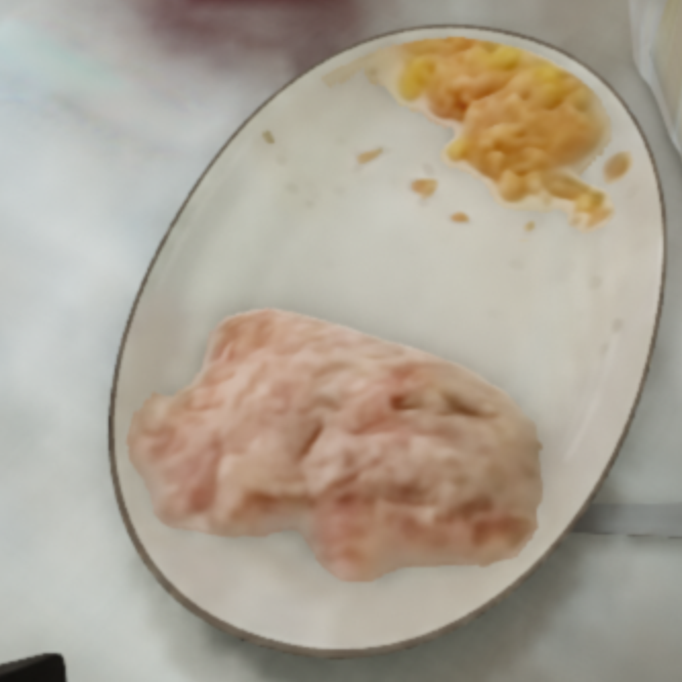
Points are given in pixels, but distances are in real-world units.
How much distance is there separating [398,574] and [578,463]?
0.076m

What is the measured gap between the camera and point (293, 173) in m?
0.428

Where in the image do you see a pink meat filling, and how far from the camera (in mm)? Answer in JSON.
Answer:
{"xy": [271, 400], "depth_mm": 335}

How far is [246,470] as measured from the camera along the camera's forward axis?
31.9cm

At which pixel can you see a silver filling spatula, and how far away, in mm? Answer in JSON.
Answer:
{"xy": [611, 517], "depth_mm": 332}

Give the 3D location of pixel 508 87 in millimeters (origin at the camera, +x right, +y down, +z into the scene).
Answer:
(78, -116, 443)

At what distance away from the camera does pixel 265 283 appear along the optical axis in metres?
0.395

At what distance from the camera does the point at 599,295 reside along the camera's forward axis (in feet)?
1.246

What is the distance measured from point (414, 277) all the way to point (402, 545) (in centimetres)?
13.1

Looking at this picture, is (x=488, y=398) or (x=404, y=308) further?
(x=404, y=308)

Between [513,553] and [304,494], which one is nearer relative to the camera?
[513,553]

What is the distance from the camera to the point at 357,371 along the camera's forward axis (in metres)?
0.342

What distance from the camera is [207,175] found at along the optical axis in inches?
15.92

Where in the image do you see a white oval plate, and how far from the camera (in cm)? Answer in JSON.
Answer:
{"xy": [564, 304], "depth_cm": 38.4}

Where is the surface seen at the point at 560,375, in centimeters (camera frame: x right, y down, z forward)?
(8.6, 1.4, 36.0)

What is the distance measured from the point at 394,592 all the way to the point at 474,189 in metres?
0.204

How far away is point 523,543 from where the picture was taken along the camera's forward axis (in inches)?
11.85

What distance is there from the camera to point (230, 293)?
38.8cm

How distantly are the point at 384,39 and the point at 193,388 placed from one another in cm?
20.7

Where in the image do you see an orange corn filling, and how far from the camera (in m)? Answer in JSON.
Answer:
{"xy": [517, 150], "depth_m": 0.431}

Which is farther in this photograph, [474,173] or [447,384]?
[474,173]
